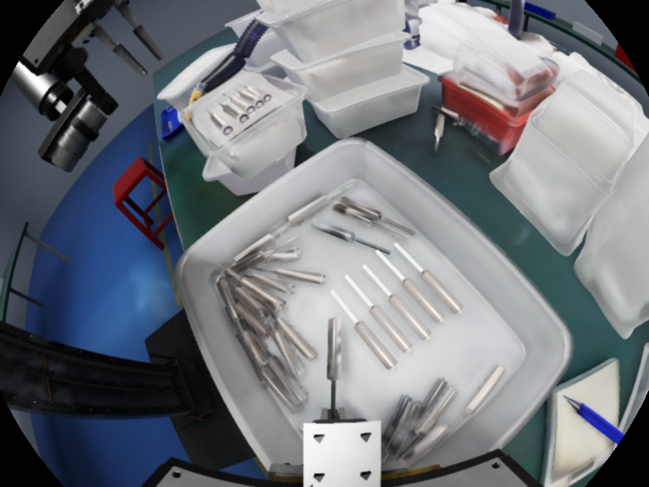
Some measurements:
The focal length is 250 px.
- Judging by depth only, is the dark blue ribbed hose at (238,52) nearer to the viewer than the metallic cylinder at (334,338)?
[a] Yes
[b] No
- b
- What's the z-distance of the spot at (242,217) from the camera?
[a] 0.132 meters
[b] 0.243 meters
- b
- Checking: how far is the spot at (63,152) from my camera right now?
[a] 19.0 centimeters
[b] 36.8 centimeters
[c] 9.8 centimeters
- a
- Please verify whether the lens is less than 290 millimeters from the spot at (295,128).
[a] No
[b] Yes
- b
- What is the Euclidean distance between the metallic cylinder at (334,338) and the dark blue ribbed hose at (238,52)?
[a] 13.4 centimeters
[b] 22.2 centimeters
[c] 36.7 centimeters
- c
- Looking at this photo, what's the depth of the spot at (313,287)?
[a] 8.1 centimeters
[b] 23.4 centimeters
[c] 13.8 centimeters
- b
